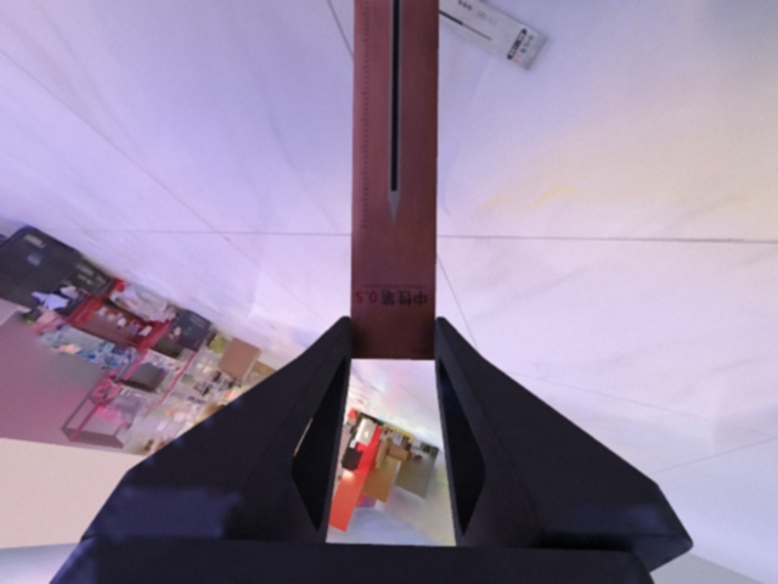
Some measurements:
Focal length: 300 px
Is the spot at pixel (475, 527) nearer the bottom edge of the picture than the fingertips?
Yes.
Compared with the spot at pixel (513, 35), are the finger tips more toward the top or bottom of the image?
Bottom.
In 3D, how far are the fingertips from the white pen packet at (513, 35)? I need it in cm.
About 35.3 centimetres.
